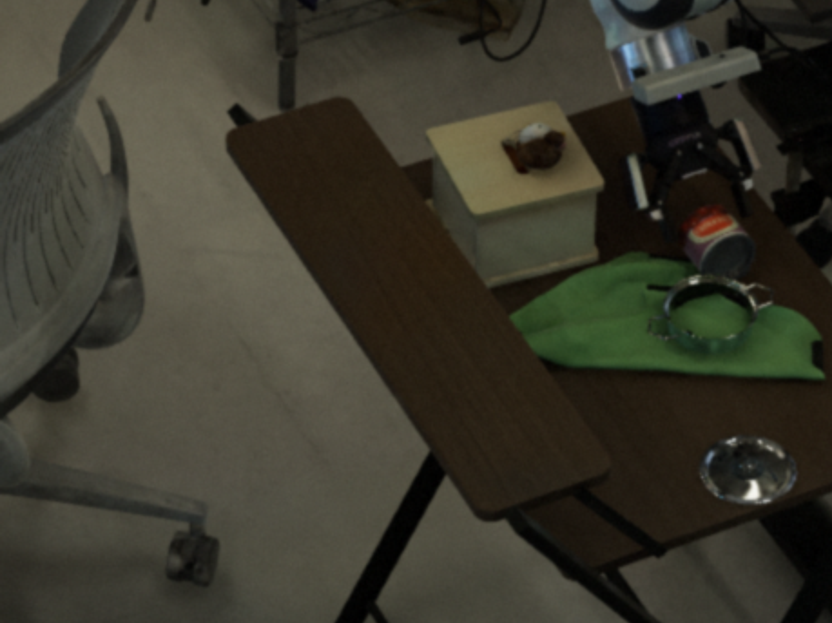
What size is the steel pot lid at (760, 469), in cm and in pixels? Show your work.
Actual size ≈ 9.8 cm
Opposite edges: (699, 469), (795, 469)
Apparent size = 795 - 699 = 96 px
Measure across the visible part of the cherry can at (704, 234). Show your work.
Actual size ≈ 6.3 cm
Opposite edges: (683, 251), (730, 215)
Apparent size = sqrt((730 - 683)^2 + (251 - 215)^2) = 59 px
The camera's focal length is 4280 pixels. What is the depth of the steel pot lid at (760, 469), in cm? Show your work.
Depth = focal length * actual size / apparent size = 4280 * 9.8 / 96 = 436.9 cm
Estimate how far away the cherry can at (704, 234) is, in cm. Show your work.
Depth = focal length * actual size / apparent size = 4280 * 6.3 / 59 = 457.0 cm
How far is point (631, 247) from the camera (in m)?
4.604
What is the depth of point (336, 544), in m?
5.237
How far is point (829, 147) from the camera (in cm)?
467.1
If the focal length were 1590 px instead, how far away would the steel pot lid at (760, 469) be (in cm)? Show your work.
Depth = focal length * actual size / apparent size = 1590 * 9.8 / 96 = 162.3 cm
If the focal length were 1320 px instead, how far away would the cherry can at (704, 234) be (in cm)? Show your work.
Depth = focal length * actual size / apparent size = 1320 * 6.3 / 59 = 140.9 cm
